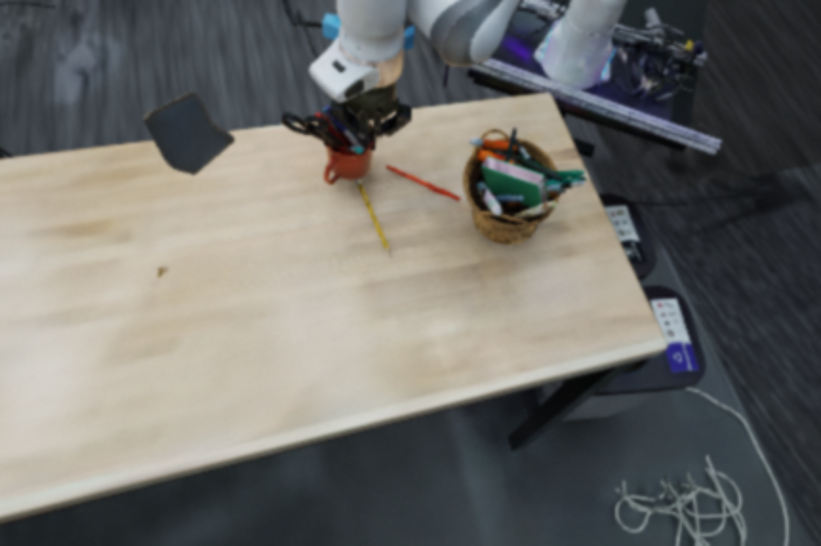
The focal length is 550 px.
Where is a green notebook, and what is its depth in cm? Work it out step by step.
Location: (517, 181)
Edge pixels: (482, 172), (548, 194)
Size in the image = sqrt((548 - 482)^2 + (194 - 172)^2) = 70 px
Physical size: about 11.1 cm
Distance from the camera = focal length * physical size / size in the image = 550 * 11.1 / 70 = 87.2 cm
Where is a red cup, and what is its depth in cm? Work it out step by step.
Location: (340, 166)
Edge pixels: (328, 163), (373, 163)
Size in the image = 373 - 328 = 45 px
Physical size: about 8.1 cm
Distance from the camera = focal length * physical size / size in the image = 550 * 8.1 / 45 = 99.0 cm
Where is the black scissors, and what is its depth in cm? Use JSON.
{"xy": [340, 143], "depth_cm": 90.2}
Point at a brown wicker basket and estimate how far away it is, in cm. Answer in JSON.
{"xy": [498, 234], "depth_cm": 95.4}
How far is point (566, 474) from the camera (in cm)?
179.0
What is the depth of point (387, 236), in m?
0.963
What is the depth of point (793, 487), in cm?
185.9
